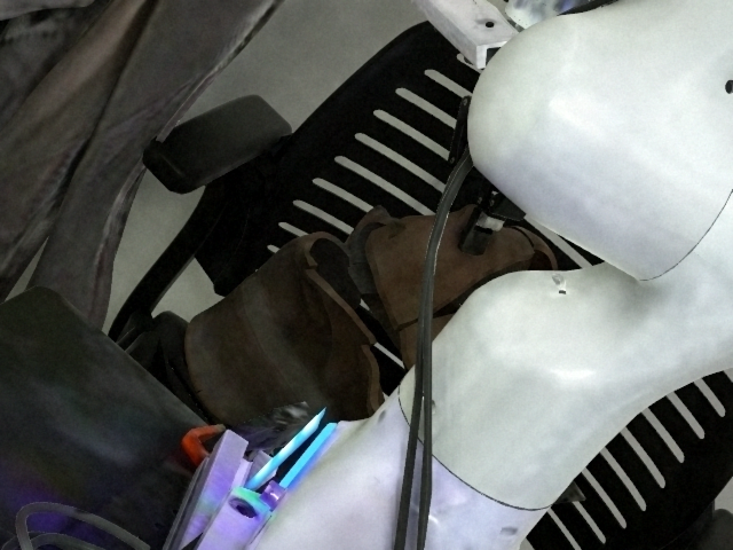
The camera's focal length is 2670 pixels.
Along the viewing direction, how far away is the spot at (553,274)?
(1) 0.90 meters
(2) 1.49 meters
(2)
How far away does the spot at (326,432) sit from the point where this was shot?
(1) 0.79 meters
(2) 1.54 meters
(2)
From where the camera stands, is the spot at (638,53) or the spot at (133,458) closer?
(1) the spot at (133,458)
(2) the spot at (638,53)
(2)
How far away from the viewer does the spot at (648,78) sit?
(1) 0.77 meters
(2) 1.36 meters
(2)
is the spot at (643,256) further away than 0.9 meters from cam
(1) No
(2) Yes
(2)
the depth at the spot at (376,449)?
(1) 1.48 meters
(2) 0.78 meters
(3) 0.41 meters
(1)
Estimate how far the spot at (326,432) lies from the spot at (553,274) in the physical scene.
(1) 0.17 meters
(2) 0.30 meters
(1)
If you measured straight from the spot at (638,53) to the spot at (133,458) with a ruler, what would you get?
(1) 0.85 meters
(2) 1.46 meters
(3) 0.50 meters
(3)
